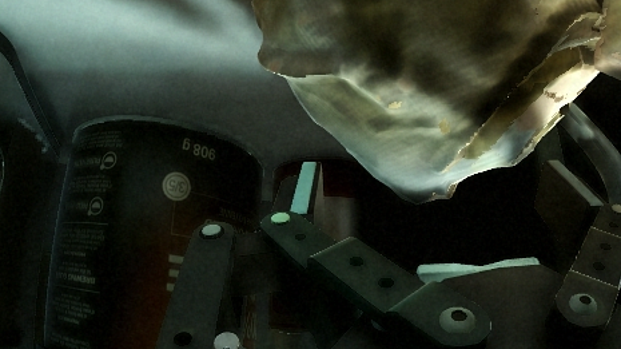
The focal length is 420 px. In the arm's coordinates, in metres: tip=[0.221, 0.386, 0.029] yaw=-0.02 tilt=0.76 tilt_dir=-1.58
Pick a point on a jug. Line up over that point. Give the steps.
Jug: pixel (589, 131)
Going straight down, the gripper lands at: (419, 57)
Error right in the picture ≈ 0.130 m
Error up in the picture ≈ -0.071 m
Picture right, in the arm's axes = (cos(yaw), sin(yaw)) = (cos(-0.02), sin(-0.02)) = (1.000, -0.020)
Picture up, in the arm's axes = (-sin(yaw), cos(yaw)) = (0.020, 1.000)
Move = error right · picture right + error up · picture up = 0.130 · (1.000, -0.020) + (-0.071) · (0.020, 1.000) = (0.129, -0.074) m
New position = tip + move = (0.221, 0.386) + (0.129, -0.074) = (0.350, 0.312) m
Length of the move = √(0.129² + (-0.074)²) = 0.149 m
Lined up to begin with (within 0.02 m)? 0.149 ≥ 0.02, so no
